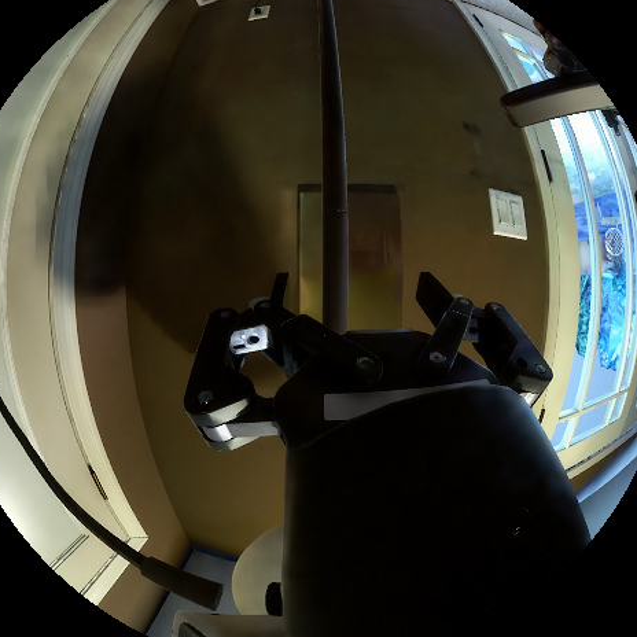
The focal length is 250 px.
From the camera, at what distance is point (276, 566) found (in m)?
0.225

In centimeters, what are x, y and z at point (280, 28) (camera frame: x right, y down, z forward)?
(-10.6, -91.5, 40.2)

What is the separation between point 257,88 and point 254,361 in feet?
2.267

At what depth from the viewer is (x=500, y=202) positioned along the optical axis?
445mm

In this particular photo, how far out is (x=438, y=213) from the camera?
0.468 meters

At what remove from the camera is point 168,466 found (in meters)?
0.591

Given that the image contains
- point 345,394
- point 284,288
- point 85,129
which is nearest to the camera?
point 345,394

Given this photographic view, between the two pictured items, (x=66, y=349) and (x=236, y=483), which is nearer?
(x=66, y=349)

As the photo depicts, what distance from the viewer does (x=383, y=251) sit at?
474 millimetres

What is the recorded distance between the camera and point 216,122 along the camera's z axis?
18.20 inches

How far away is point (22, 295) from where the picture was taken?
8.63 inches

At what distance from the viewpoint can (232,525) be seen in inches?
23.99

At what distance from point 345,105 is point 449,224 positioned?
373 mm

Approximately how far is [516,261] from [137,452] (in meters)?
1.126

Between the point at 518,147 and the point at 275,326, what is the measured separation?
2.637 feet

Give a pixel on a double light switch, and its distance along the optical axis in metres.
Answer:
(508,229), 0.454 metres

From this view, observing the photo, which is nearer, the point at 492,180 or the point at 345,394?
the point at 345,394

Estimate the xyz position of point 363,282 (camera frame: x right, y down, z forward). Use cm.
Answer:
(8.7, -7.0, 48.4)
